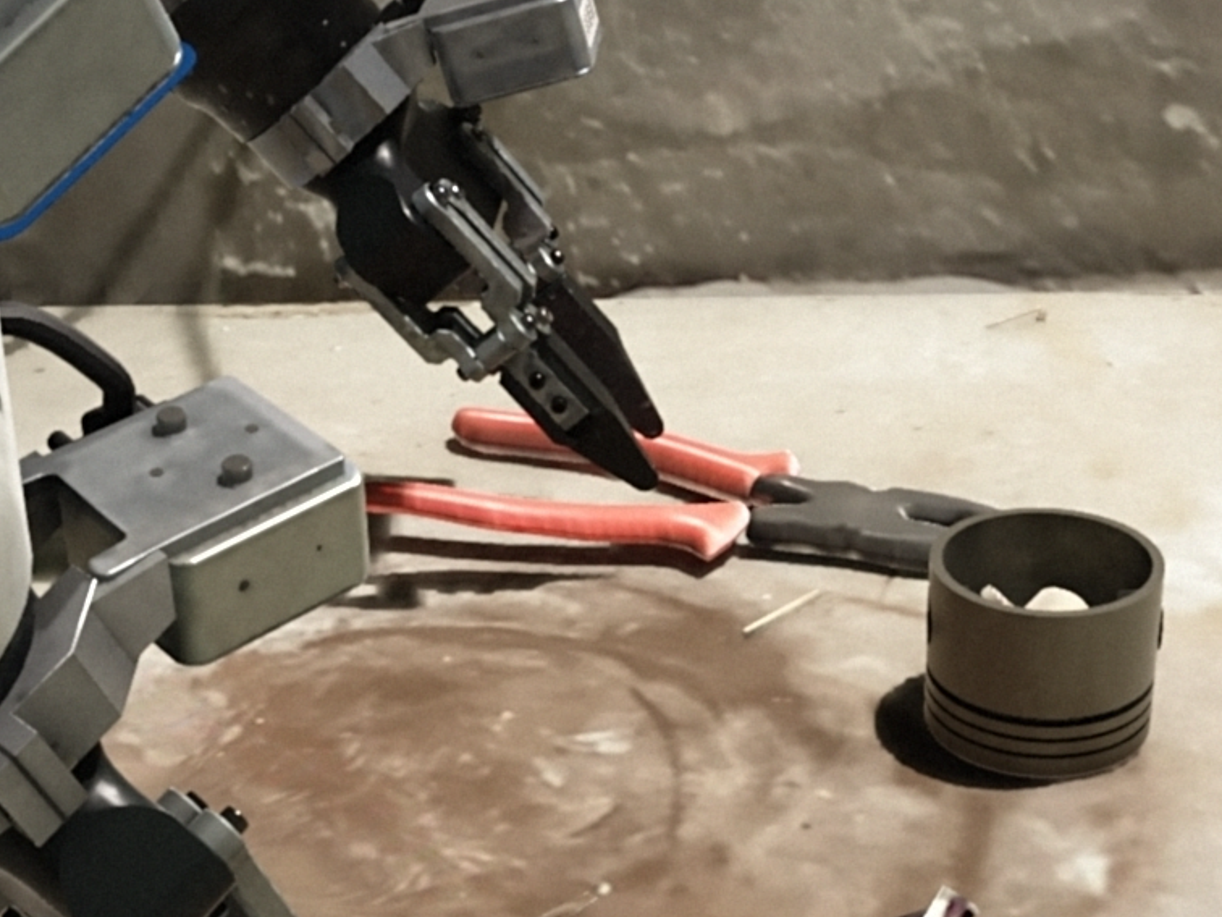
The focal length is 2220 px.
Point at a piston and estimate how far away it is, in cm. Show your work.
Pixel: (1040, 694)
Edge pixels: (926, 639), (1160, 646)
Apparent size = sqrt((1160 - 926)^2 + (646 - 639)^2) = 234 px
Physical size ≈ 6.1 cm
Depth = focal length * physical size / apparent size = 2220 * 6.1 / 234 = 57.9 cm
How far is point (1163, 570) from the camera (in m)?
0.58
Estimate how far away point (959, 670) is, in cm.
58.9
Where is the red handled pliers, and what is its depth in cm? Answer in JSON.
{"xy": [784, 526], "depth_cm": 69.9}
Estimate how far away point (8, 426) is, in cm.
34.5
